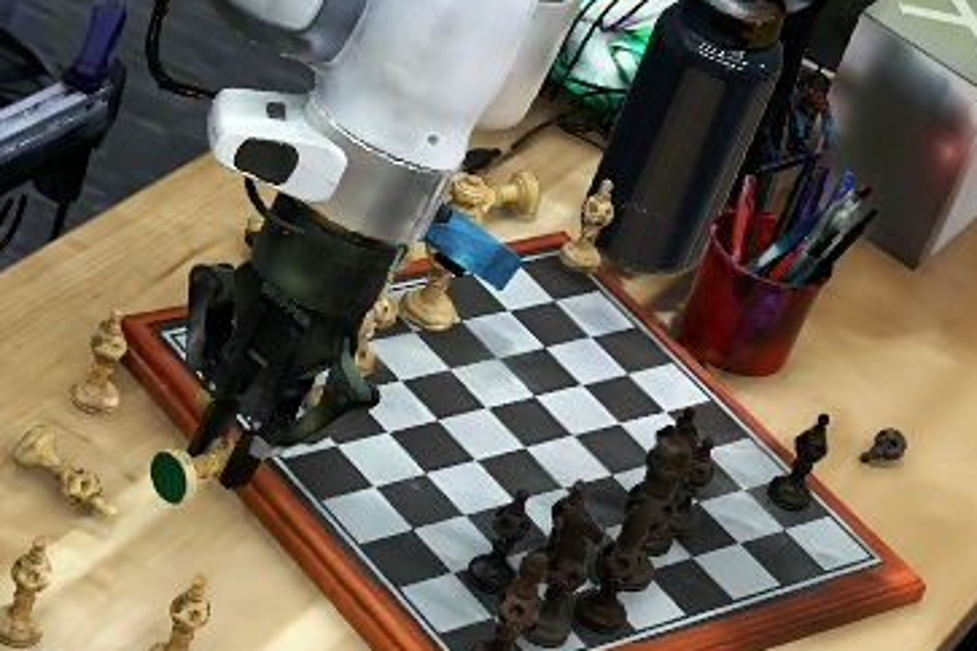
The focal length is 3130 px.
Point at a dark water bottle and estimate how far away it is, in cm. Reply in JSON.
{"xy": [687, 111], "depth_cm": 206.1}
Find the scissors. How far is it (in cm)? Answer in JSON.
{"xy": [795, 151], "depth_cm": 208.5}
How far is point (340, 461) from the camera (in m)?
1.850
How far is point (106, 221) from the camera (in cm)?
200.5
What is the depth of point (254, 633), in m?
1.737
